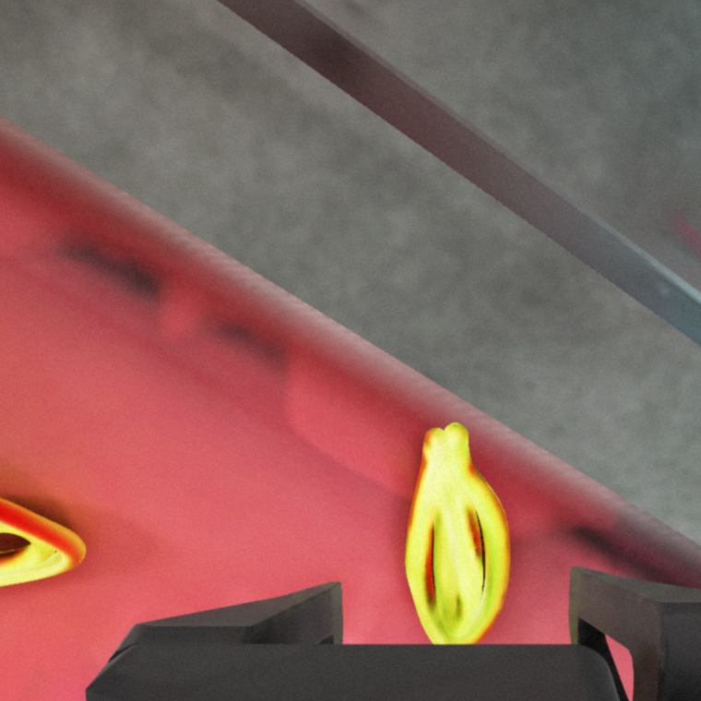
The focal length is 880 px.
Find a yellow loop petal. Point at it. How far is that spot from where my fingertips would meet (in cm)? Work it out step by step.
Where the fingertips would meet: at (456, 601), depth ≈ 20.4 cm
Yellow loop petal: at (455, 541), depth ≈ 23.0 cm
Forward = object depth − fingertip depth = 23.0 − 20.4 = 2.6 cm
Right of the fingertips ≈ 0.0 cm
Down from the fingertips ≈ -0.9 cm
Straight-line distance = √(forward² + right² + down²) = √(2.6² + 0.0² + (-0.9)²) = 2.8 cm
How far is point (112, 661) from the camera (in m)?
0.121
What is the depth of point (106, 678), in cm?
11.7
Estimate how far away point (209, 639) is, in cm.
12.4
